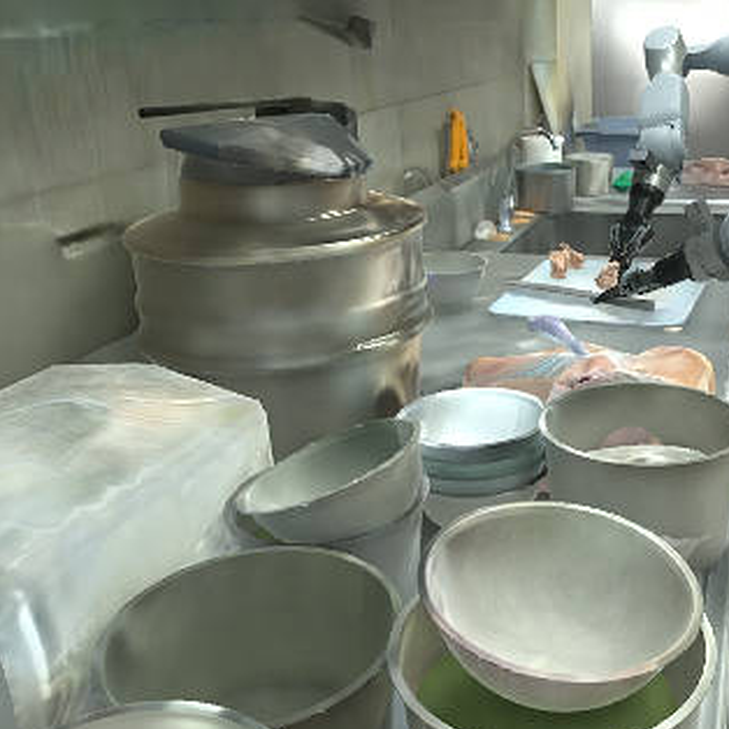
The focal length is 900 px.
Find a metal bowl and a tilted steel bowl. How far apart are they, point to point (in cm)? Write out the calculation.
Metal bowl: pixel (523, 586), depth ≈ 63.2 cm
Tilted steel bowl: pixel (300, 486), depth ≈ 82.6 cm
Gap in the image plane ≈ 20.5 cm
Depth gap = 82.6 - 63.2 = 19.4 cm
Total distance = sqrt(gap in the image plane^2 + depth gap^2) = sqrt(20.5^2 + 19.4^2) = 28.2 cm
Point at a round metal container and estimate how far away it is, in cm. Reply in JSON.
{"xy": [579, 412], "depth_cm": 93.6}
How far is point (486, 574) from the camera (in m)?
0.623
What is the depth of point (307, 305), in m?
0.902
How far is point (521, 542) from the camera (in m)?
0.638
